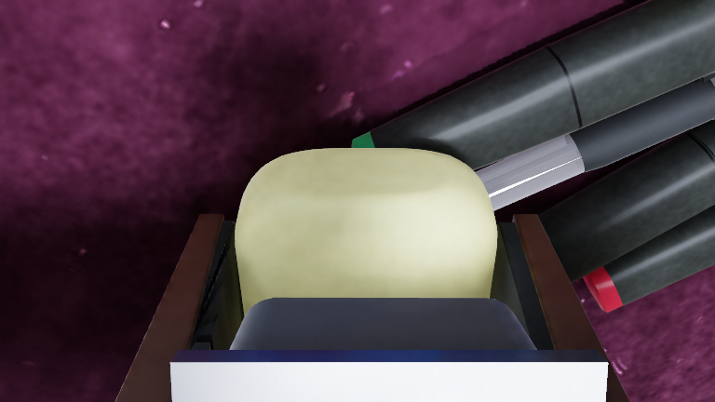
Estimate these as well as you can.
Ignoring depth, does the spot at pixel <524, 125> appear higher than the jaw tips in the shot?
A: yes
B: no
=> A
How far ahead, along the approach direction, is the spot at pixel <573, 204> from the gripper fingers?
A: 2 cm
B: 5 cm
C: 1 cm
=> A
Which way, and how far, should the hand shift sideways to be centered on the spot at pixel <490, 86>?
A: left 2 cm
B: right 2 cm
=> B
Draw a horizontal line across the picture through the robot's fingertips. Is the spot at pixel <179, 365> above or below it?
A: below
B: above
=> A
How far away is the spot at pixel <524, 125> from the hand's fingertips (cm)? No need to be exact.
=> 4 cm
